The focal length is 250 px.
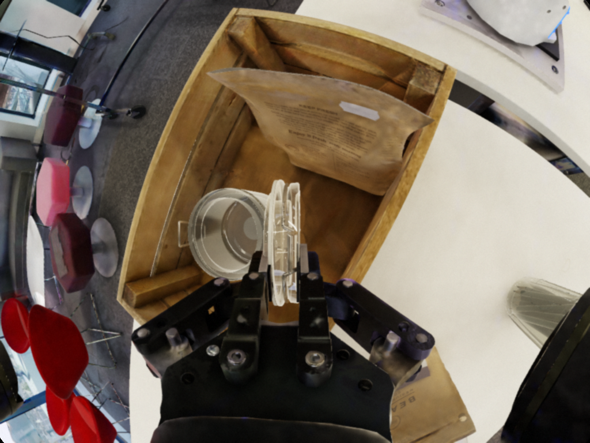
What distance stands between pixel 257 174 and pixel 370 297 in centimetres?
25.1

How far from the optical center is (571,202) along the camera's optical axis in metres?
0.208

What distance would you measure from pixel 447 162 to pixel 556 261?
234 mm

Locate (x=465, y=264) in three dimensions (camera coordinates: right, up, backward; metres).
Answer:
(0.215, -0.054, -0.265)

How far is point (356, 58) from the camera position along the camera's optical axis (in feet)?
0.627

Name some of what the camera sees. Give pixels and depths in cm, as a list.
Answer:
- brown paper bag [306, 111]: 15.7 cm
- clear glass jar [228, 252]: 32.5 cm
- dark maroon stool [96, 244]: 142.0 cm
- pink stool [50, 184]: 114.1 cm

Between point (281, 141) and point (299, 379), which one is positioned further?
point (281, 141)

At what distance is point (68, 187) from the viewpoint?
4.182ft

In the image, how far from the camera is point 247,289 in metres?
0.119

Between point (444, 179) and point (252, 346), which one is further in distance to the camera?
point (444, 179)

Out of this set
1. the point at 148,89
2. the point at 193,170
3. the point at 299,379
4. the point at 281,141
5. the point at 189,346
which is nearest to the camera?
the point at 299,379

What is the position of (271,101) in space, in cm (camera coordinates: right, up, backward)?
(-1.7, 8.3, -16.2)

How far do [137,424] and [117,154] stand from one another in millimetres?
1618

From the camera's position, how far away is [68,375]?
3.191 feet

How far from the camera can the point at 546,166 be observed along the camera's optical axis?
8.70 inches

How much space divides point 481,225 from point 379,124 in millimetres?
232

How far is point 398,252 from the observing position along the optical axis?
28.9 centimetres

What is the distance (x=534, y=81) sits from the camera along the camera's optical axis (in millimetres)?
202
